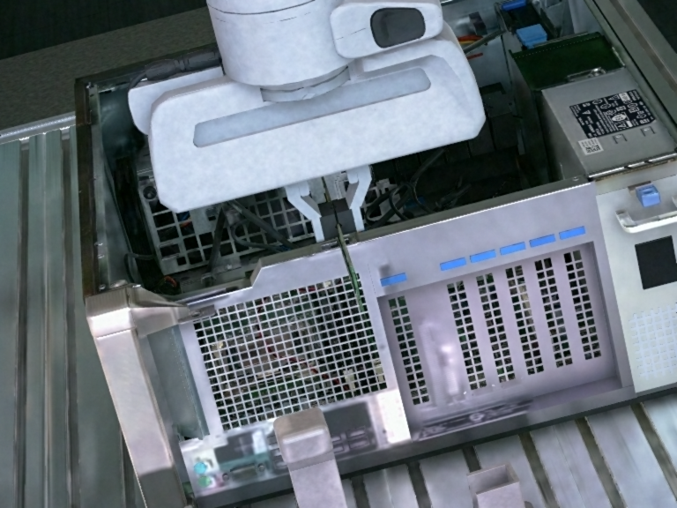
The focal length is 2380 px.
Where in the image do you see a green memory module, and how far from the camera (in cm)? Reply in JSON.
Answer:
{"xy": [342, 244], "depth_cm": 143.6}

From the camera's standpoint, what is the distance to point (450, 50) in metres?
1.384

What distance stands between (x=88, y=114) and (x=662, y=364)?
1.718 ft

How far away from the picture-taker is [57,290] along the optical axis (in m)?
2.011

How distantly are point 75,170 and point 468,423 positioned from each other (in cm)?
72.9

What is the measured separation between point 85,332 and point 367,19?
0.642 meters

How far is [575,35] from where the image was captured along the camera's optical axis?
1.803 metres

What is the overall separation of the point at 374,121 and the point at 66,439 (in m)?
0.483

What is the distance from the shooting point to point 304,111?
139.8 cm

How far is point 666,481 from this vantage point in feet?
5.041

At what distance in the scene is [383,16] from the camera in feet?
4.459

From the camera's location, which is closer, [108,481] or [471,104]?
[471,104]

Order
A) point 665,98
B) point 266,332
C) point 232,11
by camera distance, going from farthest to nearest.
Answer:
point 665,98 > point 266,332 > point 232,11

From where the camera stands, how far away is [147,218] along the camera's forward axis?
1.932m

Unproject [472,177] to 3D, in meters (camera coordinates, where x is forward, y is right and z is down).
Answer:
(1.939, 0.109, -0.062)

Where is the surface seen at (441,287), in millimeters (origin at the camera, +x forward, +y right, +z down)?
(1597, 69, 22)

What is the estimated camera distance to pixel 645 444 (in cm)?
158.1

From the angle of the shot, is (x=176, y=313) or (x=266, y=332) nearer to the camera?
(x=176, y=313)
